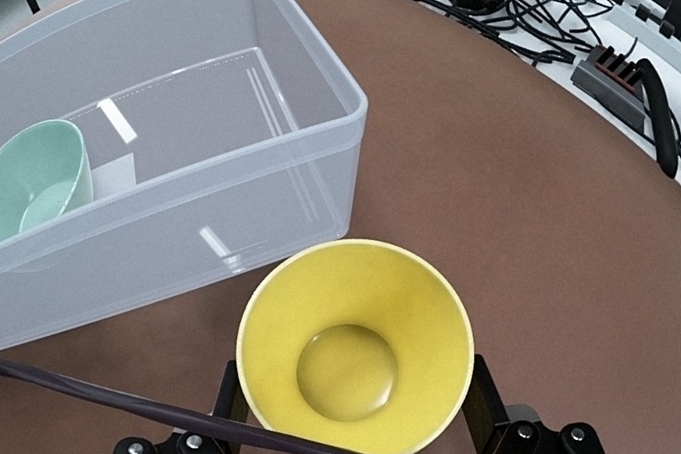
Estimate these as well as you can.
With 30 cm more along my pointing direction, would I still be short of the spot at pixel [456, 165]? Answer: no
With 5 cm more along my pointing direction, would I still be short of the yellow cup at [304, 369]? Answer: no
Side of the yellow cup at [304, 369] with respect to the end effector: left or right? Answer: left
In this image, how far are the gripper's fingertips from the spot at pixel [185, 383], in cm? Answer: 10.2 cm
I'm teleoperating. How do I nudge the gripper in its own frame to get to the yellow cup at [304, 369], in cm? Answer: 2.4 cm left, then 3.3 cm down, then 2.3 cm forward
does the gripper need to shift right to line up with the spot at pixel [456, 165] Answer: yes
